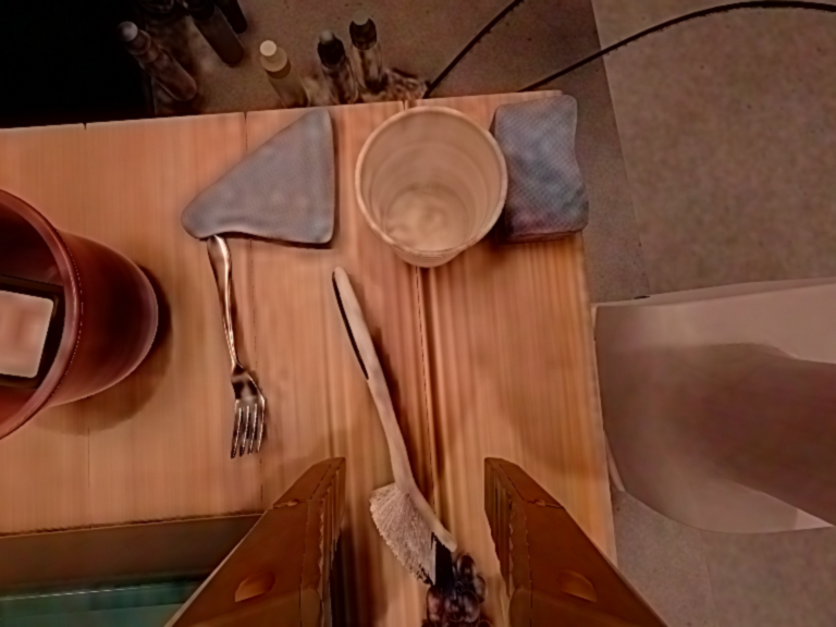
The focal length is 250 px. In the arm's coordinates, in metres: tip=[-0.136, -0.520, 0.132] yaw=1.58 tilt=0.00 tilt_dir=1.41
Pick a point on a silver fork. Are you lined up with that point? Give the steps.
Silver fork: at (250, 403)
Where the gripper would land: (417, 409)
Offset right in the image ≈ -0.144 m
Offset up in the image ≈ 0.007 m
Image right, in the arm's axes = (cos(yaw), sin(yaw)) = (cos(1.58), sin(1.58)) = (-0.009, 1.000)
Image up, in the arm's axes = (-sin(yaw), cos(yaw)) = (-1.000, -0.009)
Move = offset right × image right + offset up × image up = -0.144 × (-0.009, 1.000) + 0.007 × (-1.000, -0.009) = (-0.006, -0.144) m
Target = tip + move = (-0.136, -0.520) + (-0.006, -0.144) = (-0.142, -0.664) m
Distance to move = √((-0.006)² + (-0.144)²) = 0.144 m
Lined up (within 0.02 m)? 0.144 ≥ 0.02, so no
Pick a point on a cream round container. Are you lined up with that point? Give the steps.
Cream round container: at (454, 180)
Where the gripper would land: (417, 409)
Offset right in the image ≈ 0.033 m
Offset up in the image ≈ 0.195 m
Image right, in the arm's axes = (cos(yaw), sin(yaw)) = (cos(1.58), sin(1.58)) = (-0.009, 1.000)
Image up, in the arm's axes = (-sin(yaw), cos(yaw)) = (-1.000, -0.009)
Move = offset right × image right + offset up × image up = 0.033 × (-0.009, 1.000) + 0.195 × (-1.000, -0.009) = (-0.195, 0.031) m
Target = tip + move = (-0.136, -0.520) + (-0.195, 0.031) = (-0.331, -0.489) m
Distance to move = √((-0.195)² + 0.031²) = 0.197 m
Lined up (within 0.02 m)? 0.197 ≥ 0.02, so no
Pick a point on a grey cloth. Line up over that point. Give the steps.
Grey cloth: at (274, 208)
Where the gripper would land: (417, 409)
Offset right in the image ≈ -0.123 m
Offset up in the image ≈ 0.177 m
Image right, in the arm's axes = (cos(yaw), sin(yaw)) = (cos(1.58), sin(1.58)) = (-0.009, 1.000)
Image up, in the arm's axes = (-sin(yaw), cos(yaw)) = (-1.000, -0.009)
Move = offset right × image right + offset up × image up = -0.123 × (-0.009, 1.000) + 0.177 × (-1.000, -0.009) = (-0.176, -0.125) m
Target = tip + move = (-0.136, -0.520) + (-0.176, -0.125) = (-0.312, -0.645) m
Distance to move = √((-0.176)² + (-0.125)²) = 0.216 m
Lined up before moving (within 0.02 m)? 0.216 ≥ 0.02, so no
